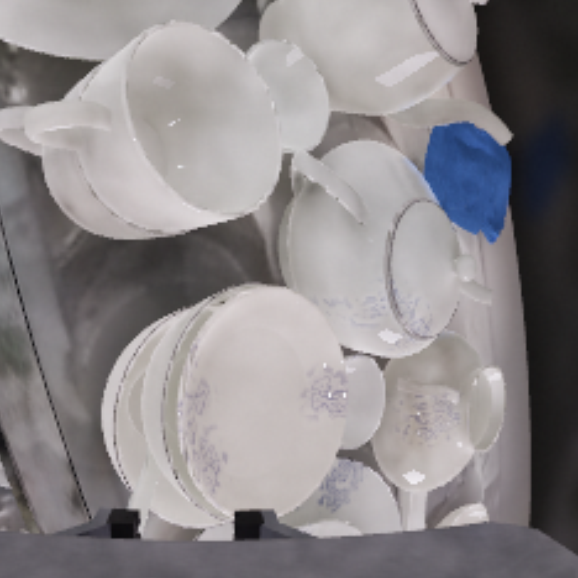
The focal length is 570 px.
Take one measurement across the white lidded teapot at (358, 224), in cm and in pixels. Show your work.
Real span ≈ 13.7 cm
Opposite edges: (356, 350), (360, 140)
Span in pixels = √((360 - 356)² + (350 - 140)²) = 210 px
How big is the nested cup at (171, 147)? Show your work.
Real span ≈ 7.8 cm
Opposite edges: (112, 59), (222, 222)
Span in pixels = √((222 - 112)² + (222 - 59)²) = 197 px
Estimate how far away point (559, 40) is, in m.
0.505
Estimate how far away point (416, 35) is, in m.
0.297
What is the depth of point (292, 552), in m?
0.134
